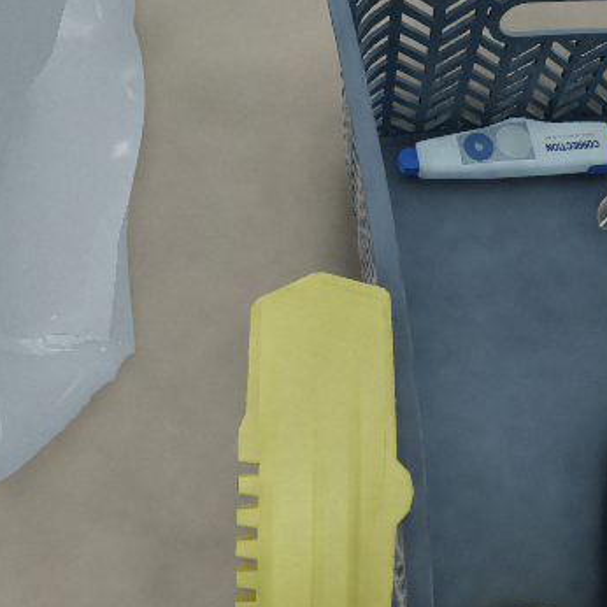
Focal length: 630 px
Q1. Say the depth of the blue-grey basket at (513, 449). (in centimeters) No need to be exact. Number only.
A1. 25

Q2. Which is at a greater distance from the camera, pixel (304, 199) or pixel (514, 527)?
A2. pixel (304, 199)

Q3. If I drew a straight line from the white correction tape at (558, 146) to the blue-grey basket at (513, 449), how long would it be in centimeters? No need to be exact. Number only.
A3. 14

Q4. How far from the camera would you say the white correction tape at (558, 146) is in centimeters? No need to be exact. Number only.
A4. 26

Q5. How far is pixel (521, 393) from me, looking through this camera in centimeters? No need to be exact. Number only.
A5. 26

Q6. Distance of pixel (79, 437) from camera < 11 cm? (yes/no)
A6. no

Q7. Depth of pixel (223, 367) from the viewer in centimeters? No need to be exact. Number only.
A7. 27

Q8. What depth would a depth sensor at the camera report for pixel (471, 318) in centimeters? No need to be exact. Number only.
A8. 27

